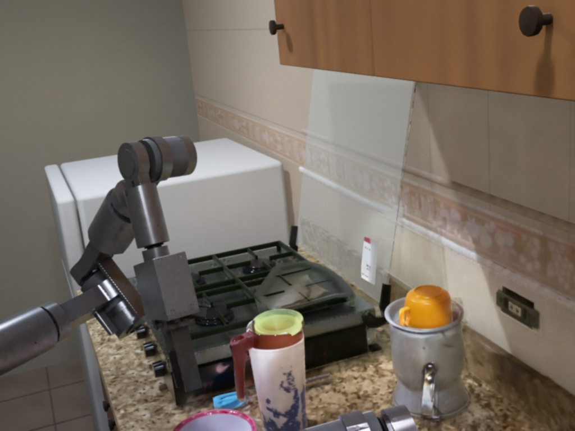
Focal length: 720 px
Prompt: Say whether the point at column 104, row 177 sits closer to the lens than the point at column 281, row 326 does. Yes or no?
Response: No

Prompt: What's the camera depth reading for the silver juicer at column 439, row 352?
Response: Approx. 1.22m

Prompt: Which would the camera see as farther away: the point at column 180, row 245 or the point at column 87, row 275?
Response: The point at column 180, row 245

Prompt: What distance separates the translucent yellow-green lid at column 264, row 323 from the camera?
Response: Approx. 1.24m

